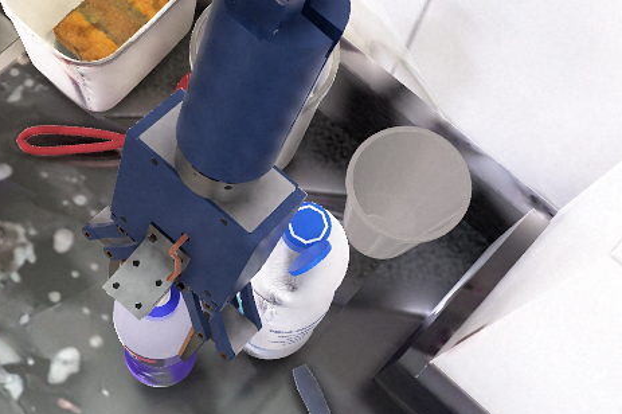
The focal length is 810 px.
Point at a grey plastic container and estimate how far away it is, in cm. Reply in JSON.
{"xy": [398, 188], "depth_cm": 73.1}
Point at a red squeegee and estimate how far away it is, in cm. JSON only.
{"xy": [45, 129], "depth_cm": 77.0}
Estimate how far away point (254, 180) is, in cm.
36.4
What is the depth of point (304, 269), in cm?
46.5
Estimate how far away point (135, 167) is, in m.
0.391
